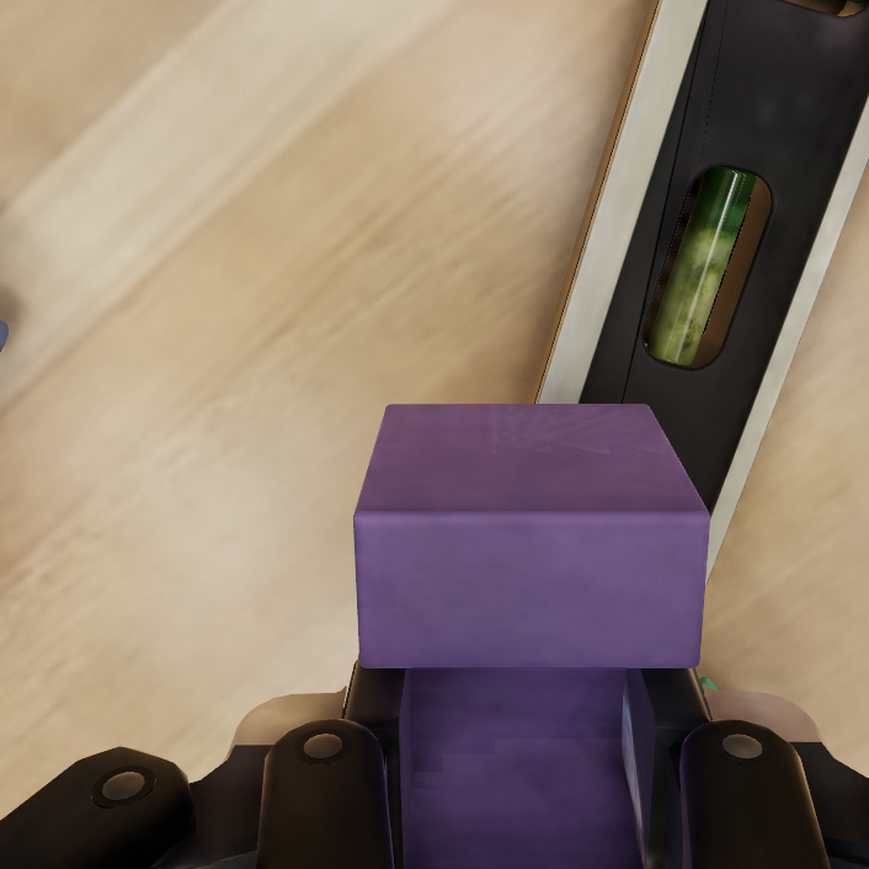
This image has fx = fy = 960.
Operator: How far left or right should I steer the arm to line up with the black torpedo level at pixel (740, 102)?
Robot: 3.9 centimetres right
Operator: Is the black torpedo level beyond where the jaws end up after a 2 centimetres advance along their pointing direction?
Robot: Yes
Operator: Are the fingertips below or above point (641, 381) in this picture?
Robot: Below
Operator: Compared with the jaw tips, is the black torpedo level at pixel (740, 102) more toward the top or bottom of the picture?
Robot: Top
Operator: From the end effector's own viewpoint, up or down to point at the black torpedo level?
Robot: Up
